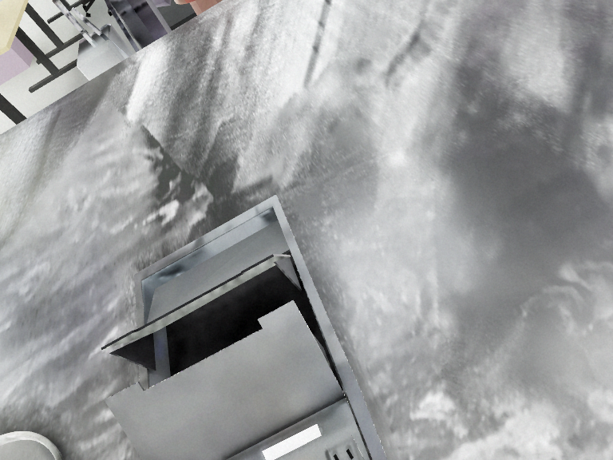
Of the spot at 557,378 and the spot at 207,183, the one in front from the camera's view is the spot at 557,378.
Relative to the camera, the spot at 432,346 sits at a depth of 40.4 cm.
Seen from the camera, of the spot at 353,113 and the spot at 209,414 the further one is the spot at 353,113.
